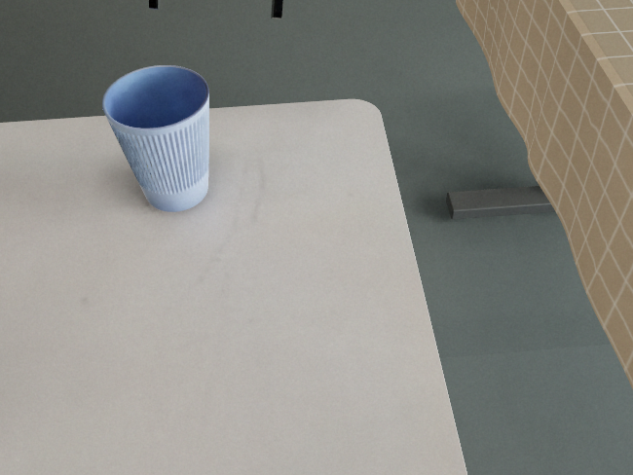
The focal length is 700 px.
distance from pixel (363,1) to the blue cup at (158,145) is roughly 72.7 inches
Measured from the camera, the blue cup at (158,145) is 20.8 inches away.
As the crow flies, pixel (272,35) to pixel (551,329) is 47.8 inches.
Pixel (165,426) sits 18.7 inches from the camera.
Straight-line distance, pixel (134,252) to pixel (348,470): 9.7 inches.
